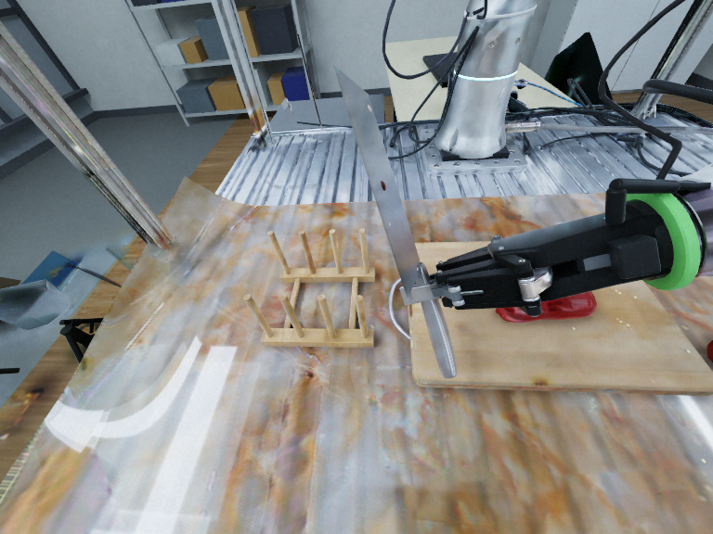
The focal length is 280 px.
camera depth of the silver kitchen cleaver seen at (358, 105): 23 cm.
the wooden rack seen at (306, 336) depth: 39 cm.
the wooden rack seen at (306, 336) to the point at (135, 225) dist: 33 cm.
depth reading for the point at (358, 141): 21 cm.
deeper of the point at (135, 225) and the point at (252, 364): The point at (135, 225).
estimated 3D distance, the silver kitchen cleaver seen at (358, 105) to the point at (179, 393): 40 cm.
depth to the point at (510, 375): 33 cm.
